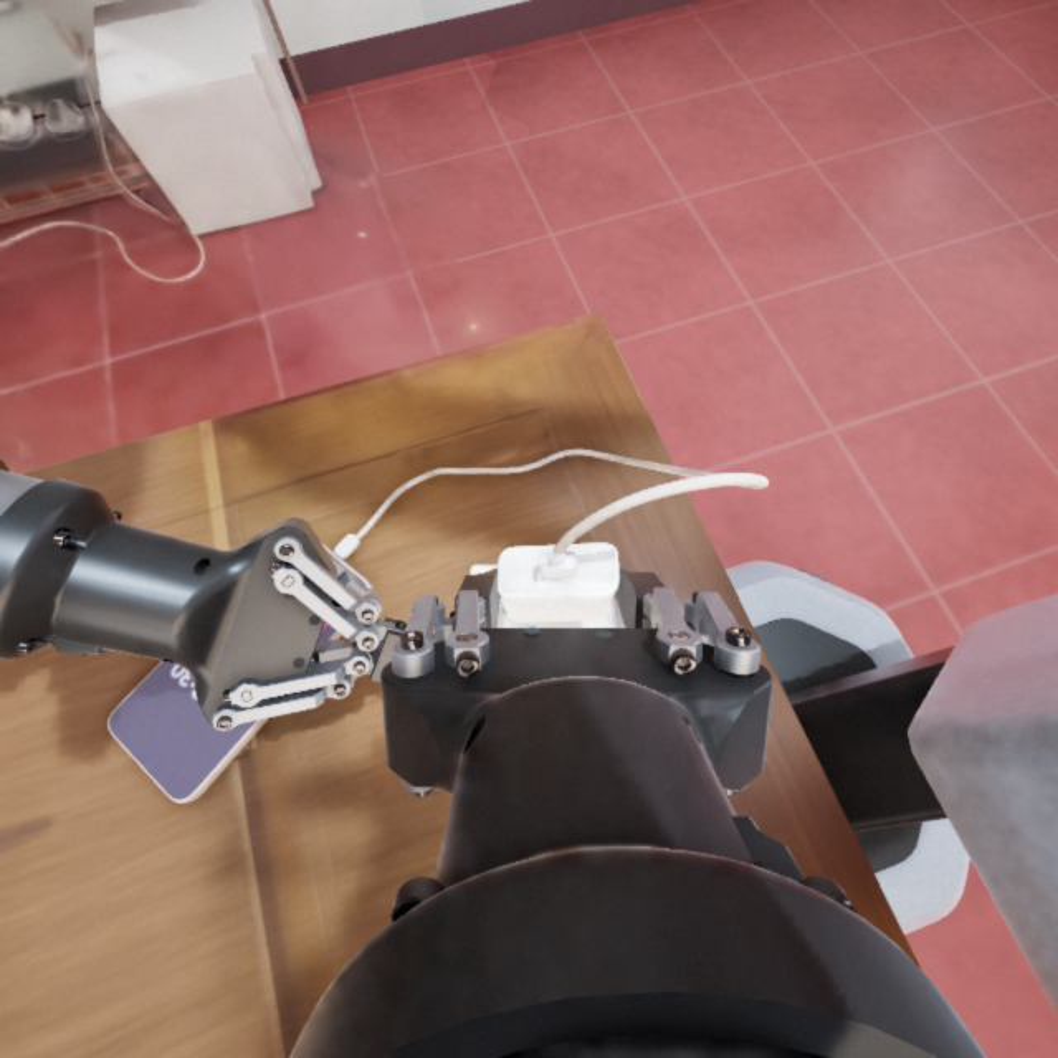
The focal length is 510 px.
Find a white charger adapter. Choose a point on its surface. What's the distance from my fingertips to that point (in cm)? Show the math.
Where the fingertips would meet: at (557, 572), depth ≈ 23.7 cm
White charger adapter: at (538, 595), depth ≈ 20.6 cm
Forward = object depth - fingertip depth = 20.6 - 23.7 = -3.1 cm
Right of the fingertips ≈ -0.9 cm
Down from the fingertips ≈ 0.7 cm
Straight-line distance = sqrt(forward^2 + right^2 + down^2) = sqrt((-3.1)^2 + (-0.9)^2 + 0.7^2) = 3.3 cm
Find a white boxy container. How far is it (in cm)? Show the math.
Position in the image: (248, 131)
Opposite edges: (120, 133), (287, 81)
Size in the image = sqrt((287 - 120)^2 + (133 - 81)^2) = 175 px
Actual size ≈ 41.5 cm
Depth = focal length * actual size / size in the image = 510 * 41.5 / 175 = 120.9 cm
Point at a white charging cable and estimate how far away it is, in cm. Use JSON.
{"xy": [701, 483], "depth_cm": 15.3}
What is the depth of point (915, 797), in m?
0.481
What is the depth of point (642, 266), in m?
1.348
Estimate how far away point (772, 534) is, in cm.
108.0
